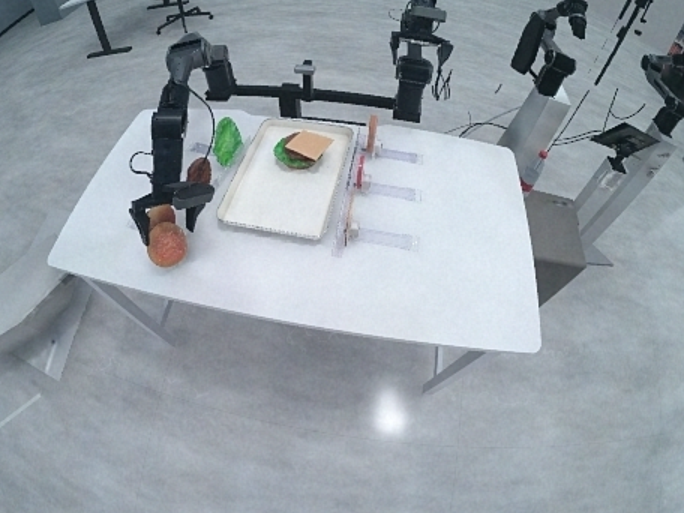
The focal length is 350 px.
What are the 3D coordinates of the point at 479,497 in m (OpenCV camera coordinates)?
(0.524, 0.927, 1.074)

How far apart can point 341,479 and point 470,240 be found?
3.181ft

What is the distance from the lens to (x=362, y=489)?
1.102 metres

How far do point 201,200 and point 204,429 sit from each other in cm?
101.6

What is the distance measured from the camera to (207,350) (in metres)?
1.354

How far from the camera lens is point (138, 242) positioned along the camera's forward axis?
2.403ft

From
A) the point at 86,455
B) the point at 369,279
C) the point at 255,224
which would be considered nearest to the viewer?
the point at 369,279

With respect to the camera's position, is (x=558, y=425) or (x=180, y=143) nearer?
(x=180, y=143)

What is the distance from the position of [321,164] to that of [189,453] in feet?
3.804

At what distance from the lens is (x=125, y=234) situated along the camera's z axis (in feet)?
2.434

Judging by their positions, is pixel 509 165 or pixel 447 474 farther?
pixel 447 474

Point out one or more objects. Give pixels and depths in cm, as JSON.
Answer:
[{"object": "clear plastic holder", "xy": [393, 192], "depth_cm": 81.4}, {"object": "green lettuce", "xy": [224, 149], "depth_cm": 83.0}, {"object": "white tray", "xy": [282, 188], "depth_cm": 81.3}, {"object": "cheese slice", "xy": [306, 144], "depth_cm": 81.9}]

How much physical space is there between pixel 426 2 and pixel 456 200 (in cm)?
51.2

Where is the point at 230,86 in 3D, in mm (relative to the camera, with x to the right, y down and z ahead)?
(-360, -545, 1010)

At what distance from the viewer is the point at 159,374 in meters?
1.287

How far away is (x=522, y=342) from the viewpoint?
639 millimetres

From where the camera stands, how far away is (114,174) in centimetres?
84.2

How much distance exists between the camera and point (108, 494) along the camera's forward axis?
999 millimetres
